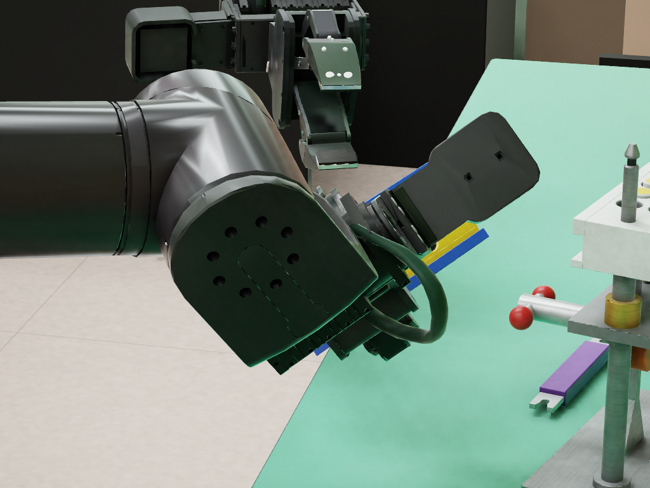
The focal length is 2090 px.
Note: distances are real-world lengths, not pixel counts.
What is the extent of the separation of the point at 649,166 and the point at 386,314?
0.839ft

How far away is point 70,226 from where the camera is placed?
3.220 ft

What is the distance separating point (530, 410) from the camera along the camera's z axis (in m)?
1.464

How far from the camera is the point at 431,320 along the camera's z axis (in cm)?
105.6

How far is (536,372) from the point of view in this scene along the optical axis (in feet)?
5.002

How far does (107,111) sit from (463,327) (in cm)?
65.3

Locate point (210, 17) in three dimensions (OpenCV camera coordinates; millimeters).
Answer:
(-83, -165, 1526)

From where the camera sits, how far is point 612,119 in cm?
211.6

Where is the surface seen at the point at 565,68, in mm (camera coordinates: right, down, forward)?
(263, -191, 2290)

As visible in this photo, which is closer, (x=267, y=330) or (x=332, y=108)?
(x=267, y=330)

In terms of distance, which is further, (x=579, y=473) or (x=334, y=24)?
(x=334, y=24)

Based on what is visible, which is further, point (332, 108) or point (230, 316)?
point (332, 108)

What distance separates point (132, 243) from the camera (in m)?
1.001

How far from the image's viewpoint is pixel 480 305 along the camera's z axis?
5.394 feet

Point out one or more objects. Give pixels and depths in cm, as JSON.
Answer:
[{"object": "cylindrical handle", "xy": [541, 300], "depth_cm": 136.9}, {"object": "blue tray", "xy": [475, 241], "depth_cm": 134.5}, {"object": "purple bar", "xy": [562, 393], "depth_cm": 146.4}]

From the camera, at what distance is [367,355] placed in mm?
1551

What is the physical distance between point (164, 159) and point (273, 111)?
1.737ft

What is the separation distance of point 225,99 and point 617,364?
14.69 inches
